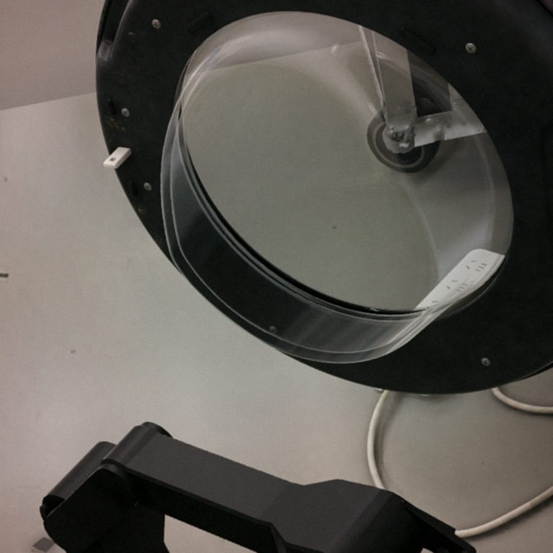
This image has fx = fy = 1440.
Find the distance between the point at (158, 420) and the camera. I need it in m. 1.68 m
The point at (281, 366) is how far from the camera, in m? 1.71 m
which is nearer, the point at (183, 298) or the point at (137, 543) the point at (137, 543)
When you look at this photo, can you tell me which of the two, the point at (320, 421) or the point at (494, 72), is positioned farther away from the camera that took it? the point at (320, 421)
